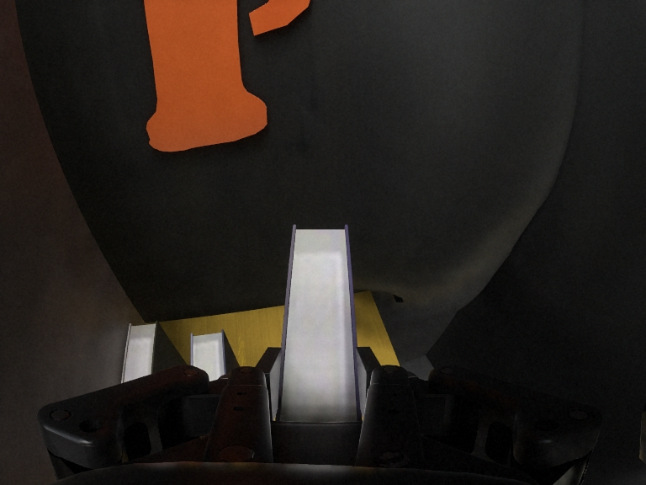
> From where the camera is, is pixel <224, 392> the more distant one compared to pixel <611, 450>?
no
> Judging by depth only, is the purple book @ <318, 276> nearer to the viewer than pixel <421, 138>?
yes
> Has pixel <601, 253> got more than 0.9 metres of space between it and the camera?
no
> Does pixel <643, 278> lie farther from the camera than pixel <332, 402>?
yes
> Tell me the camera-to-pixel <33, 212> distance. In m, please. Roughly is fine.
Pixel <33, 212> sits about 0.17 metres away.
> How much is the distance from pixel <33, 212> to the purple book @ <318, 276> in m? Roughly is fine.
Around 0.21 metres.
